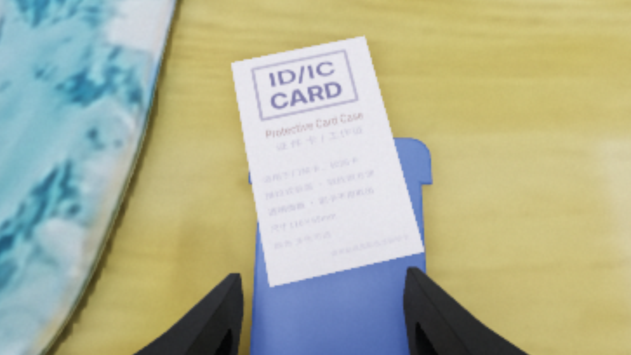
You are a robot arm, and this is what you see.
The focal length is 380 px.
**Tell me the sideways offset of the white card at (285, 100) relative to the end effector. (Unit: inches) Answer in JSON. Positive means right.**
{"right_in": -0.6}

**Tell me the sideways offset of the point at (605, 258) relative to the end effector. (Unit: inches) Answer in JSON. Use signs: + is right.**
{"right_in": 3.9}

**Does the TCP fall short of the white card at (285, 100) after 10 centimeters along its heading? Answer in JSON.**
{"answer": false}

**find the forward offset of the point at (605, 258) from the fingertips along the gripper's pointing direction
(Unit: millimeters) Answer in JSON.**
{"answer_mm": 21}

